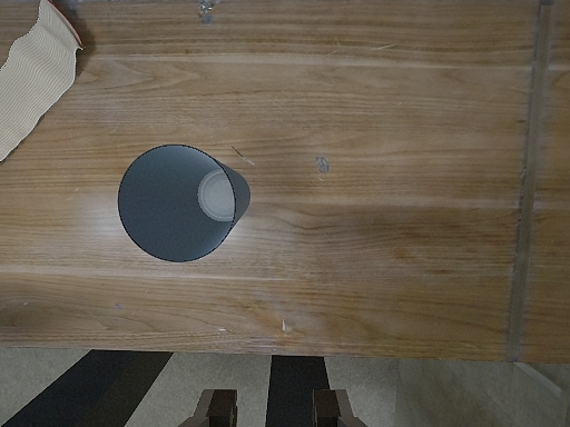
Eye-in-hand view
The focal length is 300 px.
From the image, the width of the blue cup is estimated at 0.112m.
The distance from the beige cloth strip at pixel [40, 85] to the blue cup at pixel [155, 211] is 0.270m.
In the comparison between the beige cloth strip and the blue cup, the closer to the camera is the blue cup.
